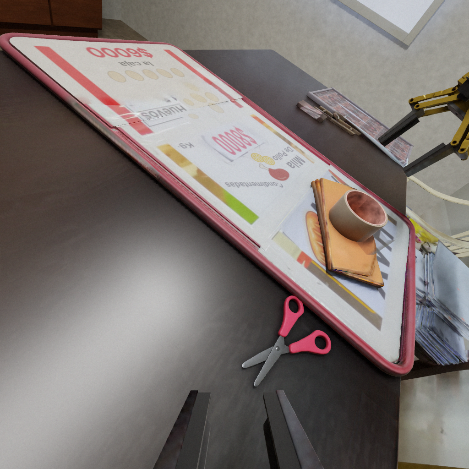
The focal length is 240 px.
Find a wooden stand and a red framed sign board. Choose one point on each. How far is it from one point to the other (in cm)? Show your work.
Wooden stand: pixel (346, 126), depth ≈ 94.7 cm
Red framed sign board: pixel (273, 215), depth ≈ 42.6 cm
Offset across the image ≈ 53.2 cm
Depth offset = 94.7 − 42.6 = 52.1 cm
Total distance = √(offset across the image² + depth offset²) = √(53.2² + 52.1²) = 74.5 cm
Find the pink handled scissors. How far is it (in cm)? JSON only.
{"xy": [269, 357], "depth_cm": 28.1}
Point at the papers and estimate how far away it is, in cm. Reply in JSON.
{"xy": [428, 271], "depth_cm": 97.0}
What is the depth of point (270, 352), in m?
0.285
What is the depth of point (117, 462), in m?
0.190
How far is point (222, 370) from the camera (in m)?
0.259
